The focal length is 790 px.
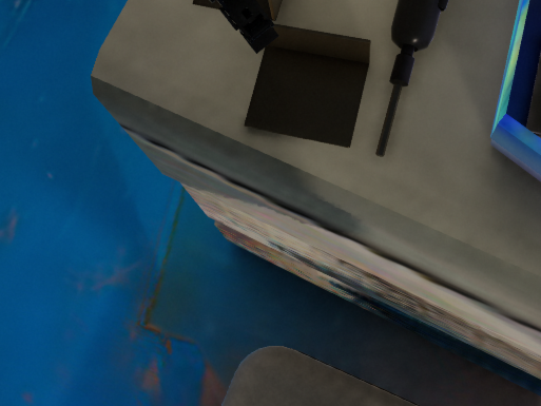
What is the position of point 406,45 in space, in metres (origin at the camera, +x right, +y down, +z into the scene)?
(0.097, -0.115, 0.575)

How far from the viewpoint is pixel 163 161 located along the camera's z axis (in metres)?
0.806

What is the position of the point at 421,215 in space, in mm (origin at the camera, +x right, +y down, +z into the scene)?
(104, 7, 572)

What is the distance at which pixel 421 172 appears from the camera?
1.876 ft

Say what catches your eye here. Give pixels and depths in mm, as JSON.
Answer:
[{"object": "black power screwdriver", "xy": [409, 34], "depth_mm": 567}]

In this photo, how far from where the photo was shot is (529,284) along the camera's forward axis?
569mm

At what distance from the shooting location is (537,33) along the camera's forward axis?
22.99 inches

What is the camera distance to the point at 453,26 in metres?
0.594

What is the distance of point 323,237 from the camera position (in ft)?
2.549

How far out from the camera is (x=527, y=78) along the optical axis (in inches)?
22.72

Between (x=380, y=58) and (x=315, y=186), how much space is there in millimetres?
107

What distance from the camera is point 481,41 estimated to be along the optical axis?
589 millimetres
